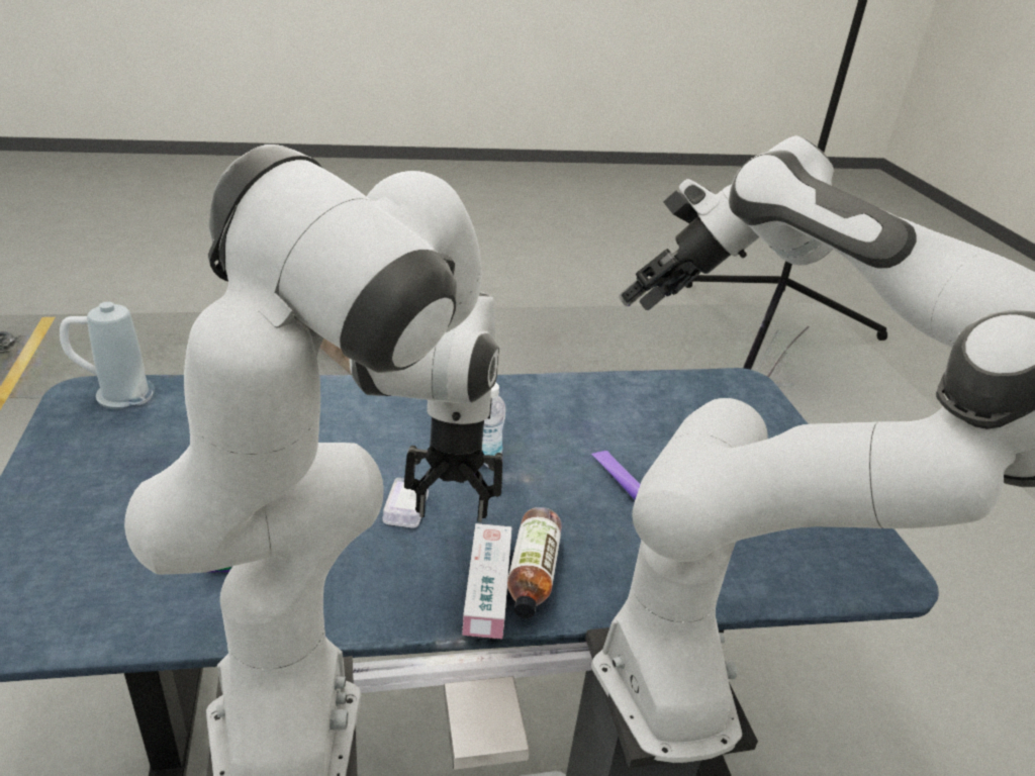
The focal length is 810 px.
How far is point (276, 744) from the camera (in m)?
0.904
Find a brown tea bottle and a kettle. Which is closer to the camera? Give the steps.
Brown tea bottle: pixel (523, 579), depth ≈ 117.9 cm
Kettle: pixel (107, 342), depth ≈ 147.8 cm
Depths: 117.9 < 147.8
Closer: brown tea bottle
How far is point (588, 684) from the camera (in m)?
1.222
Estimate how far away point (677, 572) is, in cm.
97.8
